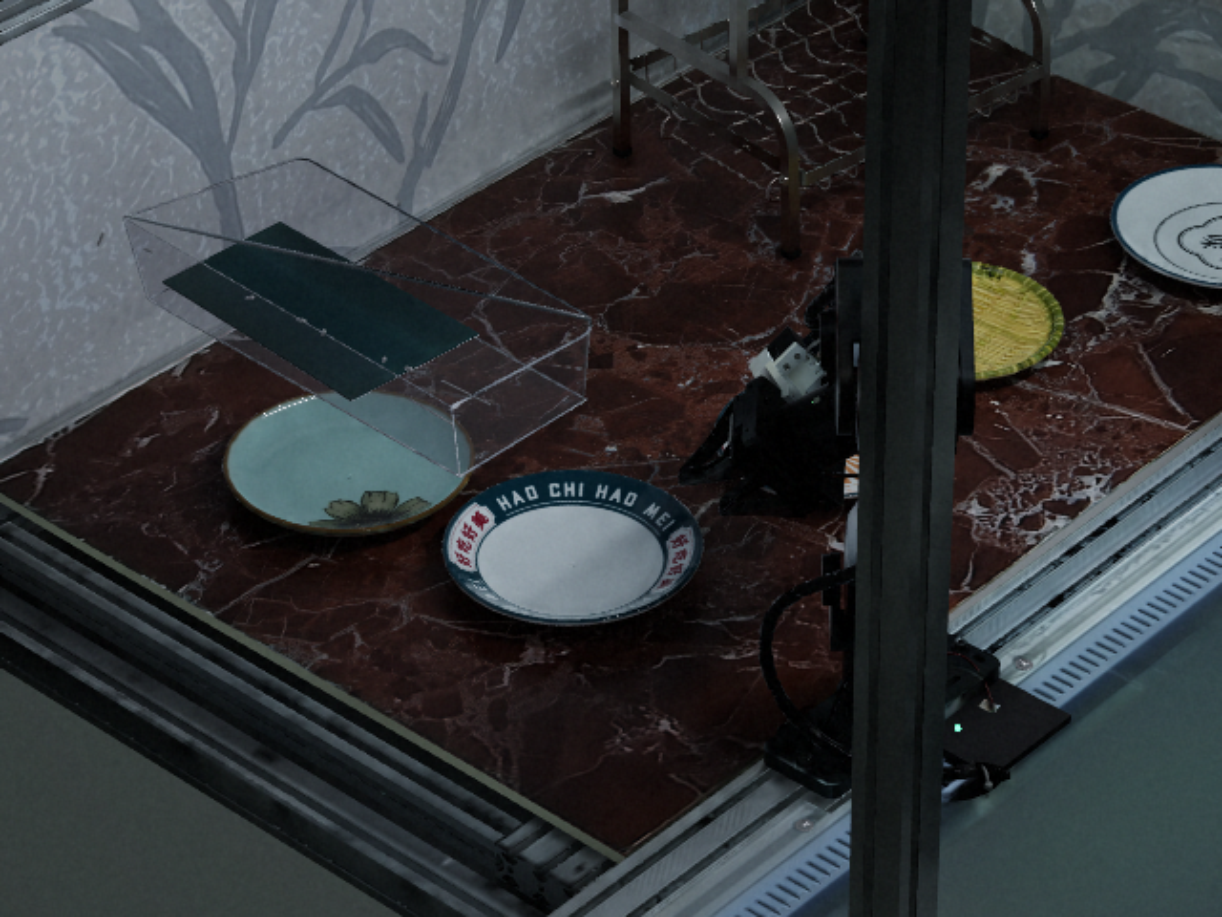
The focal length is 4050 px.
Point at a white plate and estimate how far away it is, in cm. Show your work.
Pixel: (596, 520)
Endpoints: (442, 548), (702, 548)
Span in pixels = 702 − 442 = 260 px
True span ≈ 20.1 cm
Distance from the camera = focal length × true span ÷ span in pixels = 4050 × 20.1 ÷ 260 = 313.1 cm
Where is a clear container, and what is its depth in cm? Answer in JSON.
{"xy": [506, 390], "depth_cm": 267.9}
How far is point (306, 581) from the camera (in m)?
3.16
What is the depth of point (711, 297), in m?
3.49
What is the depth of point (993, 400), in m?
3.35
